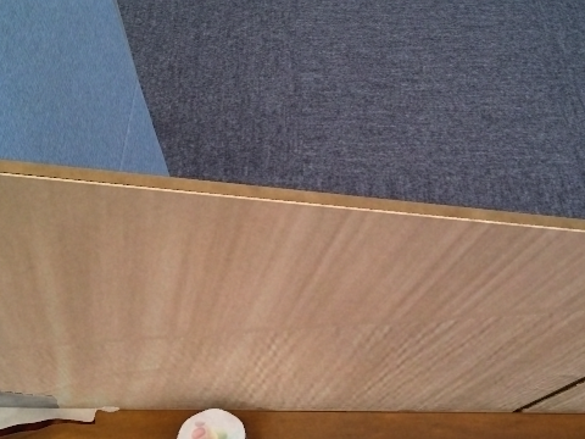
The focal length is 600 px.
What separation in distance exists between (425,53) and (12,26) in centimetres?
119.2

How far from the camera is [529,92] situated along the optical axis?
57.22 inches

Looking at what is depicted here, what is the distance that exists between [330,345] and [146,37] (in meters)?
1.458

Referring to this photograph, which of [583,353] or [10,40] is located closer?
[583,353]

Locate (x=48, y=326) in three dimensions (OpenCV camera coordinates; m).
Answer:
(-0.097, 0.042, 0.237)

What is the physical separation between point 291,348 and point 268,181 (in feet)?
3.466

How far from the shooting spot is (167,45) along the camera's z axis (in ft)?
5.044

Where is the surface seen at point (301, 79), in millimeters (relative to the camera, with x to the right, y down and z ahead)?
(22, -341, 1472)

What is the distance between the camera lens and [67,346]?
0.837 ft

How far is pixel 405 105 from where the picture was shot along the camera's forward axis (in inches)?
56.18

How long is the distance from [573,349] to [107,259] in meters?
0.194

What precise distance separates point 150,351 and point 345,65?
1.331 meters

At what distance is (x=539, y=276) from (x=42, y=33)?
1.740 ft

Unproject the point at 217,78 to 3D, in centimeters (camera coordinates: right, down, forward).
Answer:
(-18.4, -34.5, 147.3)

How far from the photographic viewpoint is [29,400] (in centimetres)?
31.9

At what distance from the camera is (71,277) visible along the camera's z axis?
0.202 metres

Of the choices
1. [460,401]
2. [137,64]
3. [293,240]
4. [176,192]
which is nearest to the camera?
[176,192]

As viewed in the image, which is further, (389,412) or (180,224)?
(389,412)

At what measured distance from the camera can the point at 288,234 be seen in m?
0.180

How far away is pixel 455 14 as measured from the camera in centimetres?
161.0

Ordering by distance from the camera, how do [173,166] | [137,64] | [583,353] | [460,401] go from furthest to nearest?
[137,64], [173,166], [460,401], [583,353]

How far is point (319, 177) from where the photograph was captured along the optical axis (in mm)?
1309
